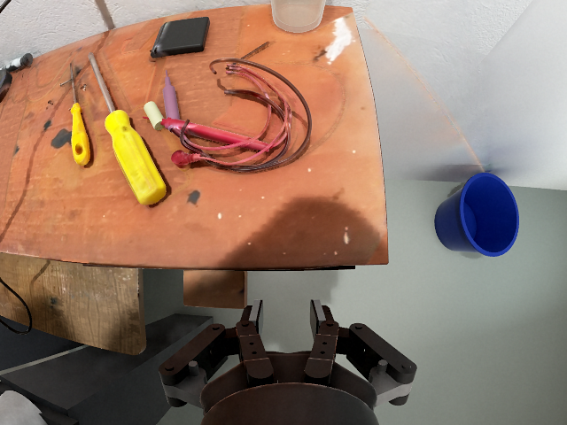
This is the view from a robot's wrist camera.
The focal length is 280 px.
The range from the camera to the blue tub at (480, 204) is 90cm.
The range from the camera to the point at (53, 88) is 26cm.
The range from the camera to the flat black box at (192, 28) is 26cm.
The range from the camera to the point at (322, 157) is 24cm.
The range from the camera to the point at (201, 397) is 11cm.
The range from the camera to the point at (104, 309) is 35cm.
